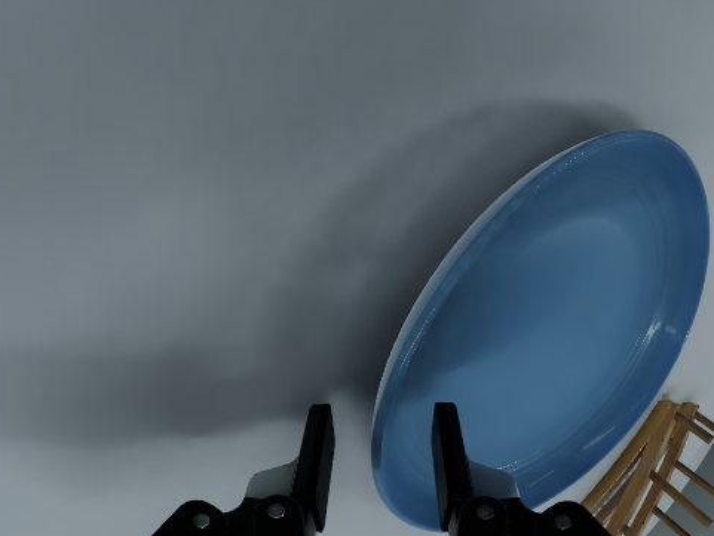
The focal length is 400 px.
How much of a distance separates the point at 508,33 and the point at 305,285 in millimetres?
102

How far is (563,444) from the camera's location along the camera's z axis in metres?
0.197

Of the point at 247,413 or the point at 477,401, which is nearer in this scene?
the point at 247,413

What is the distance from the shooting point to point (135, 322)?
104 millimetres

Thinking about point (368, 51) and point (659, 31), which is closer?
point (368, 51)

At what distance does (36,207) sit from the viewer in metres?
0.082

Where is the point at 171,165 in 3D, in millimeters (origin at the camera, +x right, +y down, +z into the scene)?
(-48, -25, 91)

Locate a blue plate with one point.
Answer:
(521,379)

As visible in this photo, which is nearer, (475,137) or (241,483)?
(475,137)

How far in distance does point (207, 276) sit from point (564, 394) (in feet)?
0.586

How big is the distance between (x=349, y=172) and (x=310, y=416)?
0.074 metres

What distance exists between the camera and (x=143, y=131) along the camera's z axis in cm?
8.6

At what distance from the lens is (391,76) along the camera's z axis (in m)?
0.099

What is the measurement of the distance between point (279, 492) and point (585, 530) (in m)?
0.077

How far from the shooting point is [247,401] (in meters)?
0.125

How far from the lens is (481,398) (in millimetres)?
156

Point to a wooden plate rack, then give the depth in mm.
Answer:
[671,414], 247 mm

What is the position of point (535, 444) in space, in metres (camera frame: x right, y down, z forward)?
(0.097, 0.102, 0.191)

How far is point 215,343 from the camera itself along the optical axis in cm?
11.4
